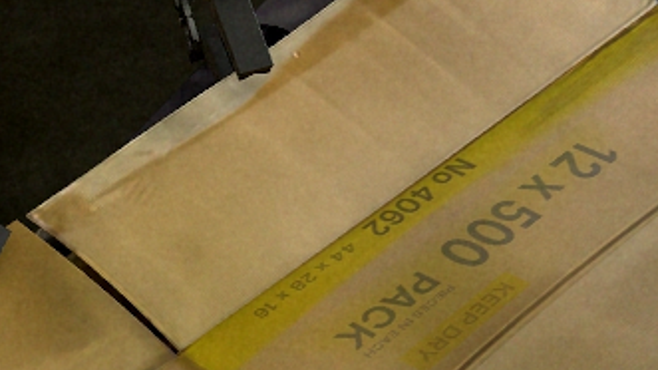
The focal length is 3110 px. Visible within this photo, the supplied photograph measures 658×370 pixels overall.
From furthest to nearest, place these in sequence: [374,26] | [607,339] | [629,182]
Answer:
[374,26], [629,182], [607,339]

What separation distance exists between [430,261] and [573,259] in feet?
0.296

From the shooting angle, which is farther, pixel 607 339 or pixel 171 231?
pixel 171 231

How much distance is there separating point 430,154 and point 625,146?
12.5 centimetres

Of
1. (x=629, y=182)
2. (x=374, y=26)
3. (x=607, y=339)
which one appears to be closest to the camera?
(x=607, y=339)

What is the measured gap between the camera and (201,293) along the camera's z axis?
1.905 m

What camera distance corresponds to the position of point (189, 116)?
199.9 cm

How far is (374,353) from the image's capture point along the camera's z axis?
6.052 feet

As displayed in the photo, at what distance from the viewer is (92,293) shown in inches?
74.55

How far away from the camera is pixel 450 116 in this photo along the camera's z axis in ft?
6.599

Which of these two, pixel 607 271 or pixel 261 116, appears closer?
pixel 607 271

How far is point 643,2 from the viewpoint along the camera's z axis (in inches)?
82.29

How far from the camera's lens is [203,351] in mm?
1876

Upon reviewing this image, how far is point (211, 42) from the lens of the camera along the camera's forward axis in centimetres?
203.6

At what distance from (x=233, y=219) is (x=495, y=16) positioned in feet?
0.814

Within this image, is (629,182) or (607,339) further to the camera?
(629,182)

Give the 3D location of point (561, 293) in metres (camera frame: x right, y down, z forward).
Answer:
(0.138, 0.064, 1.850)

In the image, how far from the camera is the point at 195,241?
1.927 m

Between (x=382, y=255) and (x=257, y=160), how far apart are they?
0.366 ft

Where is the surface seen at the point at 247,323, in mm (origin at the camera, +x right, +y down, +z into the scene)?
(-50, 84, 1890)

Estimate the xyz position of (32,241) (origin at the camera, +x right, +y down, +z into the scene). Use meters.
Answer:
(-0.183, 0.035, 1.917)

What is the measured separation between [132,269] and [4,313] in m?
0.085

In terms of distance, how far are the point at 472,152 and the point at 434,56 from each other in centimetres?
8.1
